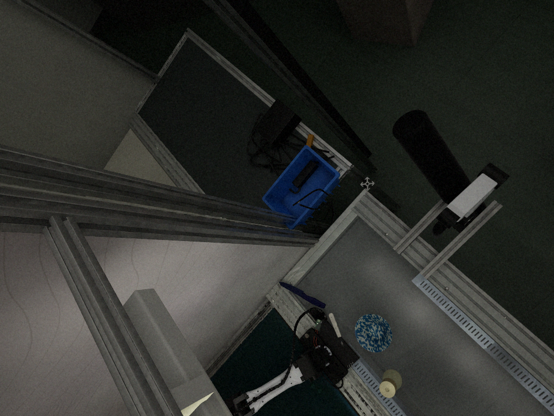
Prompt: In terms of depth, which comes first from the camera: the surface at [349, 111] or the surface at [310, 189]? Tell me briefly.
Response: The surface at [310, 189], I think.

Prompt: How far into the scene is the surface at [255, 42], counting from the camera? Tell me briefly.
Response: Depth: 2.6 feet.

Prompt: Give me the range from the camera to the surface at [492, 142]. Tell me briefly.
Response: Somewhere near 5.7 feet.

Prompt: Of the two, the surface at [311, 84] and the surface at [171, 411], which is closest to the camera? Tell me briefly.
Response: The surface at [171, 411] sits closer.

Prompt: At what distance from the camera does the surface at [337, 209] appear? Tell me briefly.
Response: Its depth is about 6.8 feet.

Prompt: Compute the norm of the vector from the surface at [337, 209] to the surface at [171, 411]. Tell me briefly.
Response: Estimated: 6.0 feet.

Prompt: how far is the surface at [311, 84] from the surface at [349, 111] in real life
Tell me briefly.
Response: That's roughly 3.3 feet.

